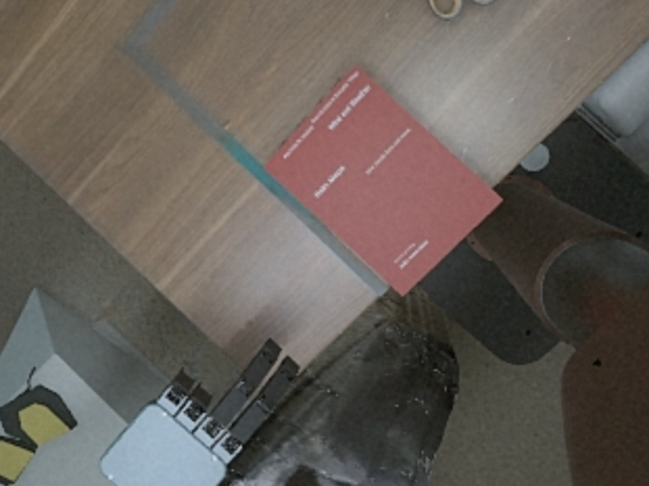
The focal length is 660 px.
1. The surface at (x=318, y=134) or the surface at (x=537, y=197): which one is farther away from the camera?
The surface at (x=537, y=197).
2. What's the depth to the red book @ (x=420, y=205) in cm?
Around 82.1 cm.
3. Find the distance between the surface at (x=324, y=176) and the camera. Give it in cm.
Around 82.1 cm.
